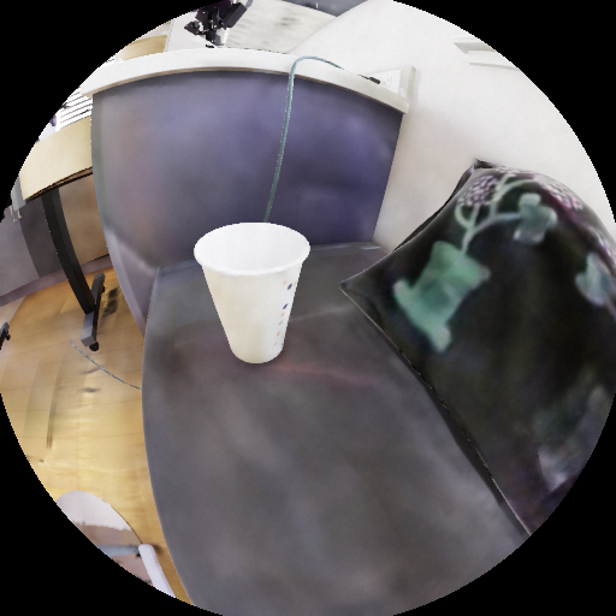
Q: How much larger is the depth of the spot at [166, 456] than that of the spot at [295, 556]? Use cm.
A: about 5.1 centimetres
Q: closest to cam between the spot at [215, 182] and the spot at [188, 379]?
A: the spot at [188, 379]
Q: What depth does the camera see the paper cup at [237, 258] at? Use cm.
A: about 20.2 centimetres
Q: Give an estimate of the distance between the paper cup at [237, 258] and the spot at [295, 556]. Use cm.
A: about 26.5 centimetres
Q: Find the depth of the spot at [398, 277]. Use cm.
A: about 22.6 centimetres
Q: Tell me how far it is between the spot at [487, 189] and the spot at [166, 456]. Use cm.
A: about 42.1 centimetres
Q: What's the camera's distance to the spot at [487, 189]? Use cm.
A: about 16.0 centimetres
